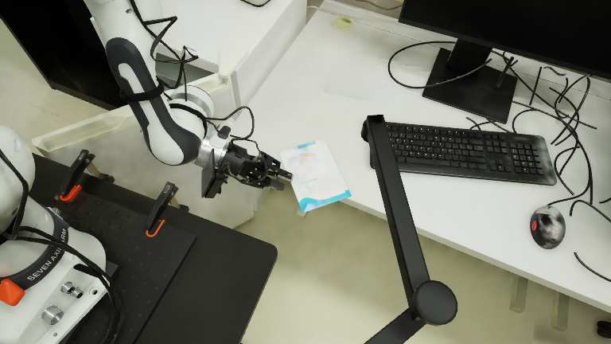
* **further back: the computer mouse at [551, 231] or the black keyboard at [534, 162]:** black keyboard
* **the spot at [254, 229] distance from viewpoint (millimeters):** 1661
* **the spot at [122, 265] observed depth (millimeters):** 698
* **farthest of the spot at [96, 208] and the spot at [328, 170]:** spot at [328, 170]
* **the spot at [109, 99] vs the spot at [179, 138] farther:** spot at [109, 99]
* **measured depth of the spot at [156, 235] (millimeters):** 732
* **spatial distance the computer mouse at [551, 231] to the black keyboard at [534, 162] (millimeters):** 214
